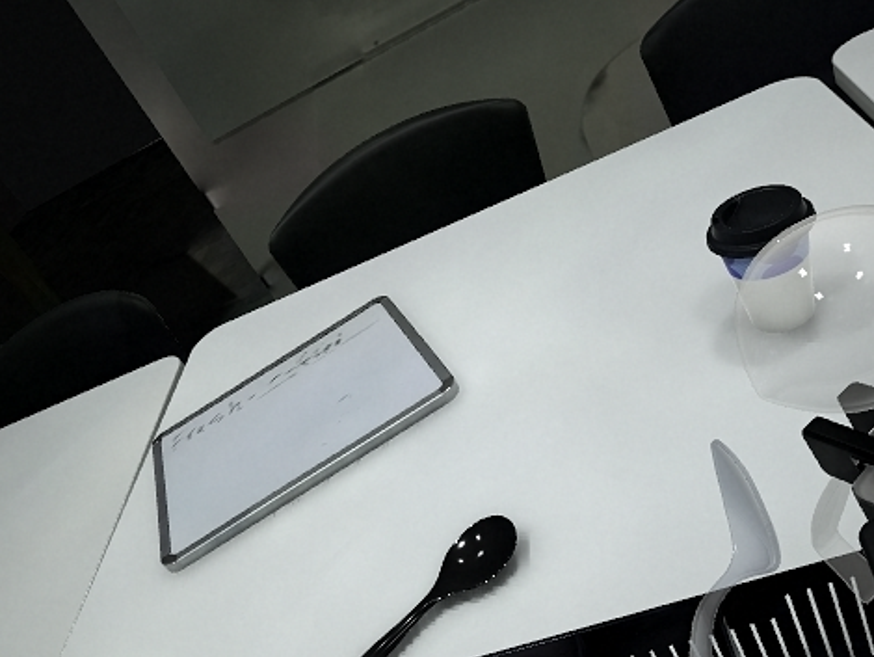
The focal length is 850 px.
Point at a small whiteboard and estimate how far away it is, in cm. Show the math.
Pixel: (317, 380)
Edges: (158, 510), (425, 341)
Size in the image = √((425 − 158)² + (510 − 341)²) = 316 px
Physical size ≈ 35.7 cm
Distance = focal length × physical size ÷ size in the image = 850 × 35.7 ÷ 316 = 96.0 cm
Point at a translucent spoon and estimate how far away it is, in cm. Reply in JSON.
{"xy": [861, 322], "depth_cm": 19.4}
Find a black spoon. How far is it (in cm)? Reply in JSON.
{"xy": [495, 533], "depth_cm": 67.9}
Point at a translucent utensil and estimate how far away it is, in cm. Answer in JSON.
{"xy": [746, 535], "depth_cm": 41.8}
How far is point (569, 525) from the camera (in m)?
0.66
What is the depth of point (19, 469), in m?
1.26
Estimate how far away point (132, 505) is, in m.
1.02
